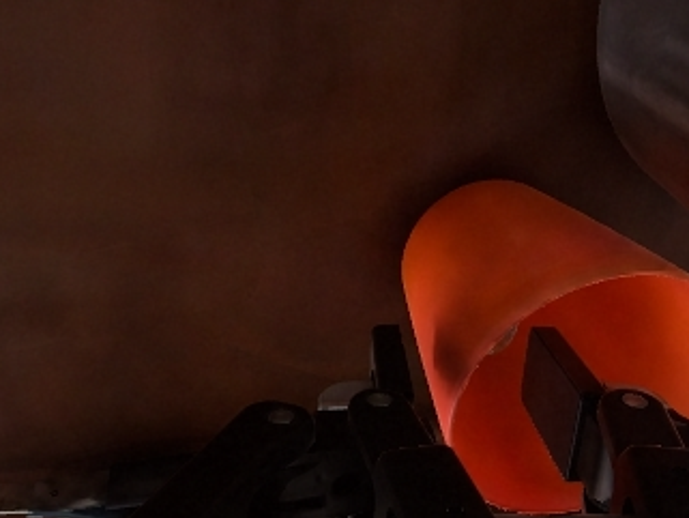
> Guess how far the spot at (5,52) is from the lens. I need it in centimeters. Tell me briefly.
The spot at (5,52) appears at a camera distance of 18.2 centimeters.
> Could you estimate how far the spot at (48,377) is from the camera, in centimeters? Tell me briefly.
From where the picture was taken, the spot at (48,377) is about 22.8 centimeters away.
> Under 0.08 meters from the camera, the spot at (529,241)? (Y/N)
N
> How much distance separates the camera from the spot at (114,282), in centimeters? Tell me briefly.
The spot at (114,282) lies at roughly 21.7 centimeters from the camera.
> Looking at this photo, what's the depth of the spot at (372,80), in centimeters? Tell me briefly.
Measured from the camera, the spot at (372,80) is 20.3 centimeters away.
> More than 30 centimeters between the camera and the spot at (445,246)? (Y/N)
N
